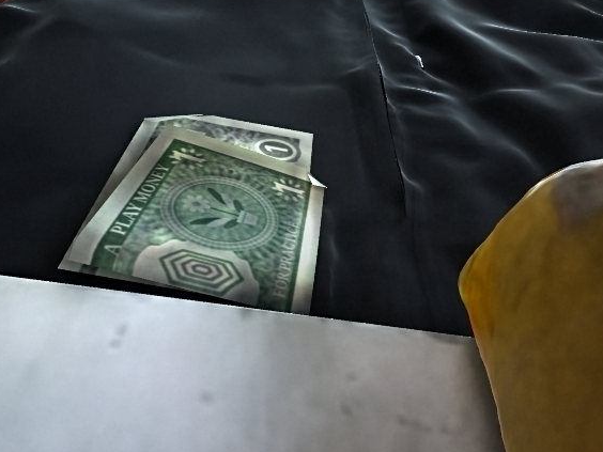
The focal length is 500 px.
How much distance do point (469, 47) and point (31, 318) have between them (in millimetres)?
245

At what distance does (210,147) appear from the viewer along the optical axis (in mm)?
169

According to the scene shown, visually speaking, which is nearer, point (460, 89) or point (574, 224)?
point (574, 224)

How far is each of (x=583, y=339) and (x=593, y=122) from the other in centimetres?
17.0

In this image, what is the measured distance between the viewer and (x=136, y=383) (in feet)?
0.365

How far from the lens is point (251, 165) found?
16.9cm

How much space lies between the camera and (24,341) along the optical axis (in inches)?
4.52

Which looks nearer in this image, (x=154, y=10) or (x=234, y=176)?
(x=234, y=176)

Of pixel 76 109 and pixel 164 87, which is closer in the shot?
pixel 76 109

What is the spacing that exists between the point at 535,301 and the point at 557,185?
0.023 m

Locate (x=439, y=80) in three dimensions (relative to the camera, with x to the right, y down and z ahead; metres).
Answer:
(0.073, -0.077, 0.263)

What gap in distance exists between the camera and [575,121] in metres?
0.214

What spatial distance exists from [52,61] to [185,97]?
0.052m

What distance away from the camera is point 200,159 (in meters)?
0.164

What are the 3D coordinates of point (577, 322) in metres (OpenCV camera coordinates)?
(0.046, 0.016, 0.082)

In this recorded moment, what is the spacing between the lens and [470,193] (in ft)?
0.627

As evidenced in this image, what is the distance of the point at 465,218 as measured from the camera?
0.182 m

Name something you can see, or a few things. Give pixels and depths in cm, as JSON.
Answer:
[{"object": "green banknotes", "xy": [252, 236], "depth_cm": 14.6}]
